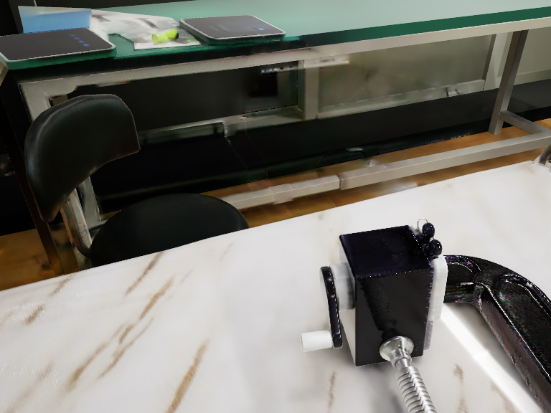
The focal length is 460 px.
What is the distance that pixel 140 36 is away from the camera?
3.610 feet

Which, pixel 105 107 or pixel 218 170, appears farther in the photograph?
pixel 218 170

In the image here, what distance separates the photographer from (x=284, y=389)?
0.29m

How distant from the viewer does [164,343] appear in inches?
12.93

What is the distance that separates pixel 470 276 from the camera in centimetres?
35.4

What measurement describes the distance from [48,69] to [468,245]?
88.3 centimetres

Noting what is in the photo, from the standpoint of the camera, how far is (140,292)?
1.219 ft

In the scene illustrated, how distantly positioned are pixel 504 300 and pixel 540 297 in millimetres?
27

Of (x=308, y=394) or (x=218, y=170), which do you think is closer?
(x=308, y=394)

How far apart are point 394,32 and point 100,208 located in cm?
124.1

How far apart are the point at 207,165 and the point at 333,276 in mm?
1719

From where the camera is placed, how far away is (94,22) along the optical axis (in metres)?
1.25

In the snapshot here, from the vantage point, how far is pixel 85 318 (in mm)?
349

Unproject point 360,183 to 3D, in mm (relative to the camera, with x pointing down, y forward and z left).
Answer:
(-90, 1762, -329)

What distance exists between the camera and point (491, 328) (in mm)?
331

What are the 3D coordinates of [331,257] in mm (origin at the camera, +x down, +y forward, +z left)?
(45, 405, -49)

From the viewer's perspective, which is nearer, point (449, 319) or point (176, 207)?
point (449, 319)
